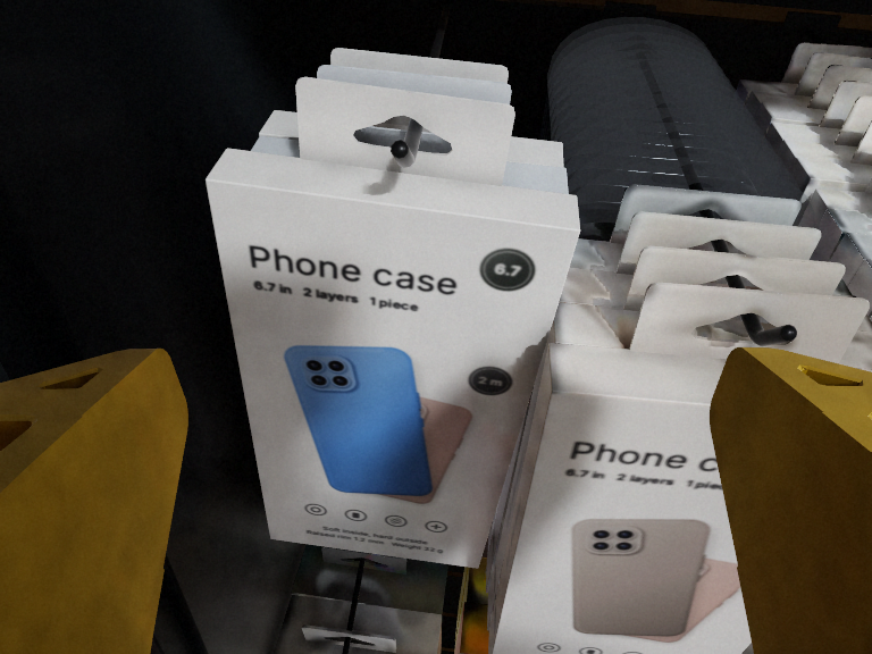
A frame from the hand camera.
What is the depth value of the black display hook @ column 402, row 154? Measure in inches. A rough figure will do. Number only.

5

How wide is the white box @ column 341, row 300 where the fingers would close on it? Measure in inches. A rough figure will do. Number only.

3

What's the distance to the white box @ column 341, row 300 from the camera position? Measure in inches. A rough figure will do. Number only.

7

